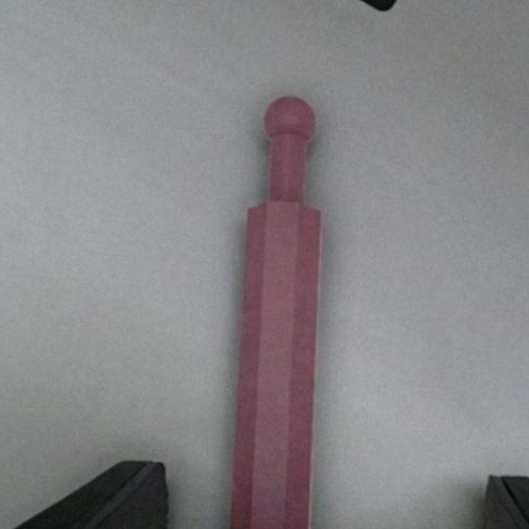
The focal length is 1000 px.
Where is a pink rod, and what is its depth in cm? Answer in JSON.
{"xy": [282, 500], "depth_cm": 14.9}
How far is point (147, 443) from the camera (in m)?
0.163
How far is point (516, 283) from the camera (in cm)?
16.8
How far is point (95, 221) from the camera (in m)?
0.171
